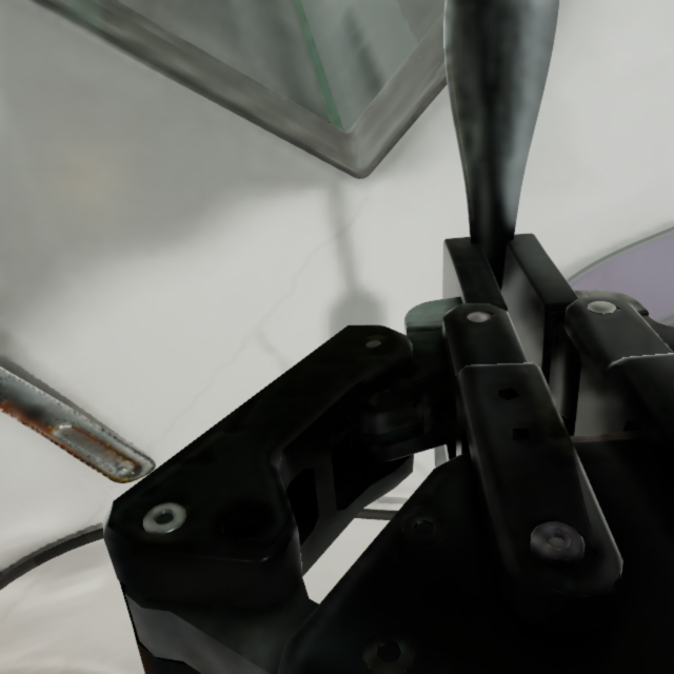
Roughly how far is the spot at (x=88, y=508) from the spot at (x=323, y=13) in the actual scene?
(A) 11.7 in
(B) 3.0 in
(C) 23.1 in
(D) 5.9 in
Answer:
A
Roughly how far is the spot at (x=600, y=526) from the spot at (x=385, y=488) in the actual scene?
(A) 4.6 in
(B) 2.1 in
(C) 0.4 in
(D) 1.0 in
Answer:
B
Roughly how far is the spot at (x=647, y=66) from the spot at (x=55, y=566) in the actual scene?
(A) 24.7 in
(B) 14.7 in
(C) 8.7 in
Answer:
B
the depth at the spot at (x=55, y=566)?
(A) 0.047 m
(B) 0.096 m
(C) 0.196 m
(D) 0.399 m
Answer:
D
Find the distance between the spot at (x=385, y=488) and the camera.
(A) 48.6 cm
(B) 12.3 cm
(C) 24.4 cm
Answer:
B
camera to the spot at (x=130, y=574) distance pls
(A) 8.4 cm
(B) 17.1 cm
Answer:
A
